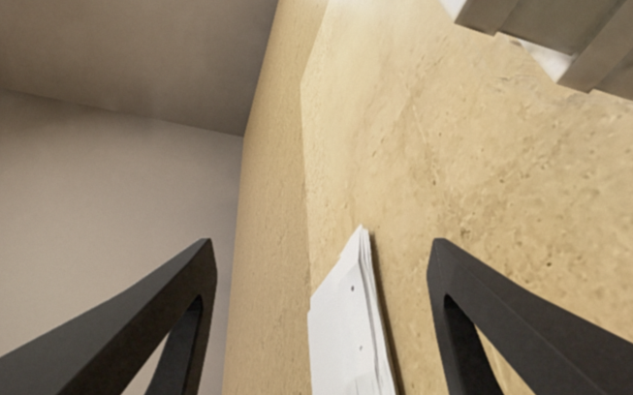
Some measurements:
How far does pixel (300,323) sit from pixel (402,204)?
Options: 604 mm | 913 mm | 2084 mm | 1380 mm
604 mm
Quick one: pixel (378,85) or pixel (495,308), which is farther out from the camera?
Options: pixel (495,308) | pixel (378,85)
pixel (378,85)
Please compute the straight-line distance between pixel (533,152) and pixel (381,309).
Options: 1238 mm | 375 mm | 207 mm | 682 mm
375 mm
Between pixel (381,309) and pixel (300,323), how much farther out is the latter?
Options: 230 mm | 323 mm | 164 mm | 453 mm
453 mm
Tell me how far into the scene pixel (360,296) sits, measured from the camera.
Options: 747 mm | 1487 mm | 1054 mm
747 mm
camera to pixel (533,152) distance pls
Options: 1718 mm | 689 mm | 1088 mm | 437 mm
437 mm
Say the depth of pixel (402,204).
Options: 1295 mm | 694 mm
694 mm
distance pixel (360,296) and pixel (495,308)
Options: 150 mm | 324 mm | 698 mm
698 mm
